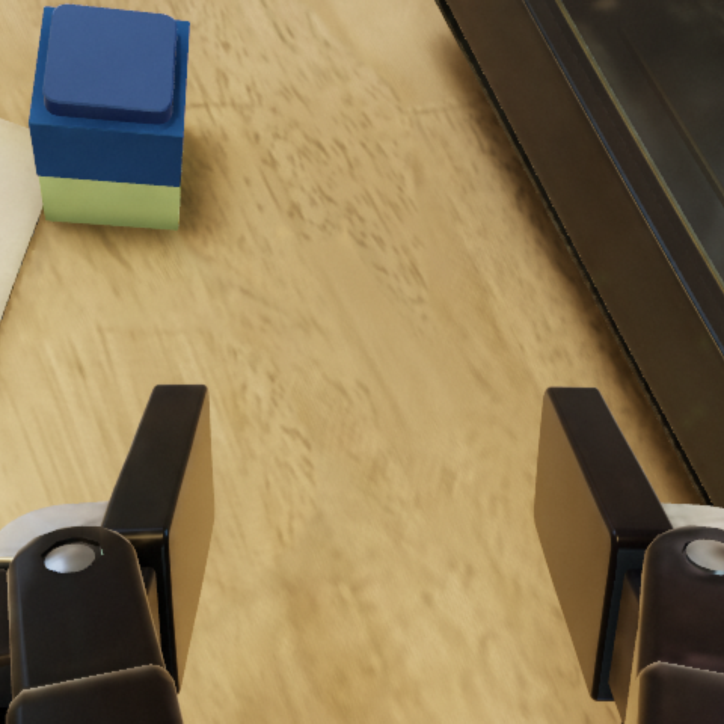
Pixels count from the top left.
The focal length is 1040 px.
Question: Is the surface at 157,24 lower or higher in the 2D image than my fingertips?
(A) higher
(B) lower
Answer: A

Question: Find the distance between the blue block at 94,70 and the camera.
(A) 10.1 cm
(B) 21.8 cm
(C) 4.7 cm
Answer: B

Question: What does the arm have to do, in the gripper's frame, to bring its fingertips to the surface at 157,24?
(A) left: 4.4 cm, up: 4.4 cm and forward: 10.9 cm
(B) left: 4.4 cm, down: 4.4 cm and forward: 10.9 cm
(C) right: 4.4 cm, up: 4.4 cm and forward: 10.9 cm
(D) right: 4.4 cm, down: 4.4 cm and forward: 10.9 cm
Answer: A

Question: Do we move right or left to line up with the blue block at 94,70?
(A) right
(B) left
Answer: B

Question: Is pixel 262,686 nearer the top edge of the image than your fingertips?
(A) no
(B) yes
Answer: A

